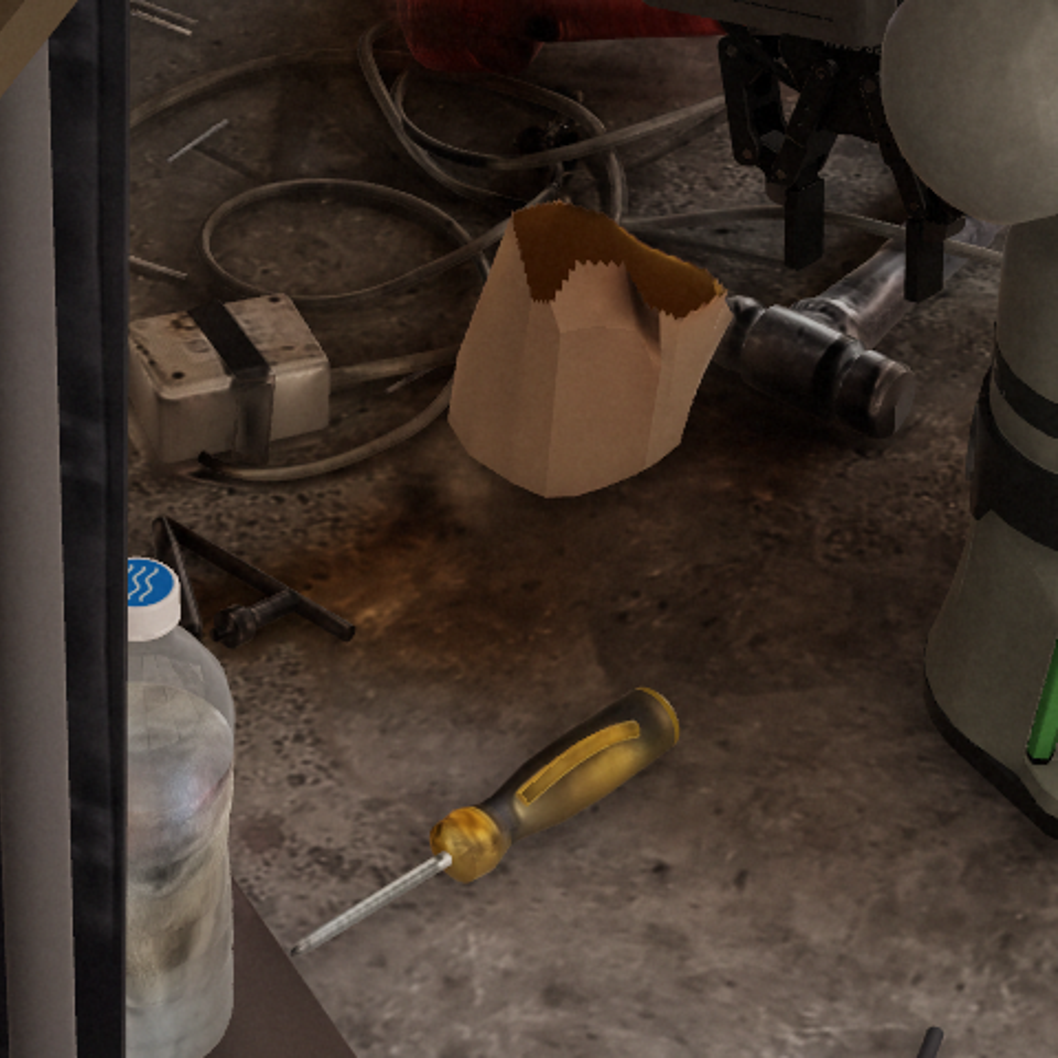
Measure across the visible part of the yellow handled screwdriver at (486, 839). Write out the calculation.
Real size ≈ 2.6 cm
Edge pixels: (464, 806), (500, 860)
Apparent size = √((500 - 464)² + (860 - 806)²) = 65 px
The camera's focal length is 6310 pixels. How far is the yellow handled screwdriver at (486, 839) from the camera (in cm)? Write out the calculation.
Depth = focal length · real size / apparent size = 6310 · 2.6 / 65 = 252.4 cm
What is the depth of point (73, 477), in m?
1.811
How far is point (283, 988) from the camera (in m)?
2.402
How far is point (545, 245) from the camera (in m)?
2.727
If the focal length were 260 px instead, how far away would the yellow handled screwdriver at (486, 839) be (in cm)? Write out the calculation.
Depth = focal length · real size / apparent size = 260 · 2.6 / 65 = 10.4 cm
